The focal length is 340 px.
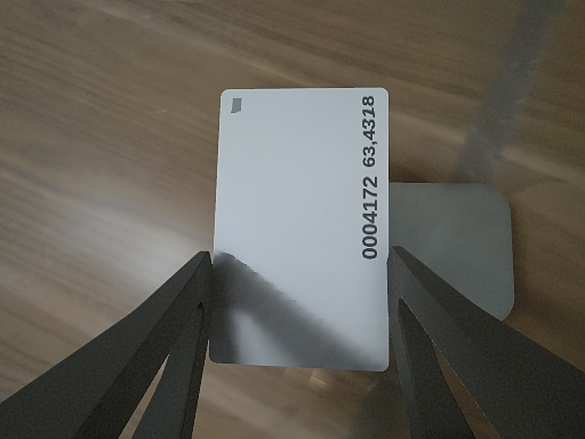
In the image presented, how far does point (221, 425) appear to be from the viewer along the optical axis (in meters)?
0.17

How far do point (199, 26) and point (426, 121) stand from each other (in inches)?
5.68

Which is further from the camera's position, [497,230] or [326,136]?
[497,230]

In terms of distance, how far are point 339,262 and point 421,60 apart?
141 mm

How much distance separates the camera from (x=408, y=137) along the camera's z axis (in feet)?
0.59

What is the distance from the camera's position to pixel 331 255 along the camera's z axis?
10.4 centimetres

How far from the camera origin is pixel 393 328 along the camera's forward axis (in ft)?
0.31

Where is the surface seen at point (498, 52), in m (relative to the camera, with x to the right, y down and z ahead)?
(0.110, -0.090, 0.182)

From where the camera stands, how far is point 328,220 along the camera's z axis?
10.5 cm

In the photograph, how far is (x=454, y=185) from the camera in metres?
0.15

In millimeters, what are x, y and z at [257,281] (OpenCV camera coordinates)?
(-11, 19, 105)

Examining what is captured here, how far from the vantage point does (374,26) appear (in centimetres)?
19.2

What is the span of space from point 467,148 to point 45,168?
9.45 inches

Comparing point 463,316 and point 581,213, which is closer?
point 463,316

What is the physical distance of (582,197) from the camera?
0.17 metres

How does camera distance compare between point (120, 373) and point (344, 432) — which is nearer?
point (120, 373)

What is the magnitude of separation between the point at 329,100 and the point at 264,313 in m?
0.07
